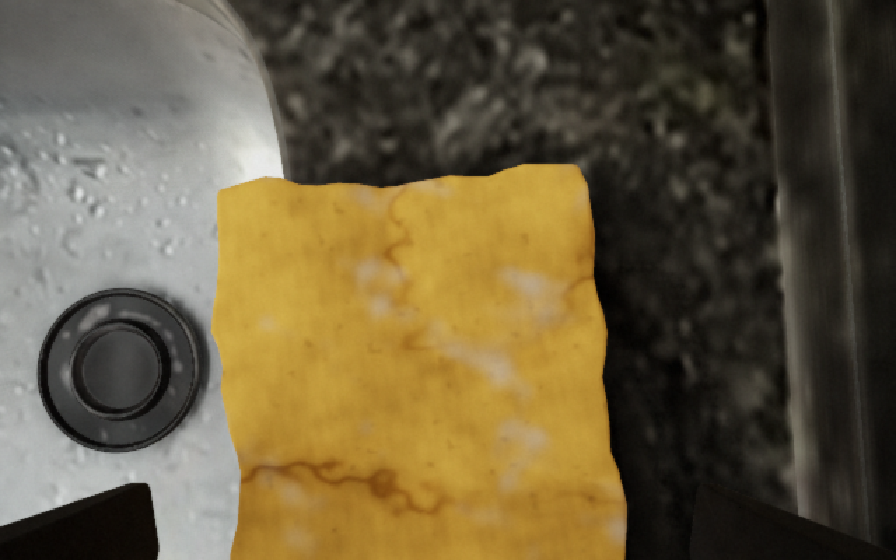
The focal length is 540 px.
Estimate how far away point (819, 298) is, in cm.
10.9
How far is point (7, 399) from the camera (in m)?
0.244
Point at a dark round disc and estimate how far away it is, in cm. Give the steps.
Position in the image: (88, 374)
Edge pixels: (119, 288), (119, 453)
Apparent size = 453 - 288 = 165 px
True size ≈ 7.2 cm
Distance = focal length * true size / apparent size = 540 * 7.2 / 165 = 23.6 cm
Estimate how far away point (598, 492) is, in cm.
9.9
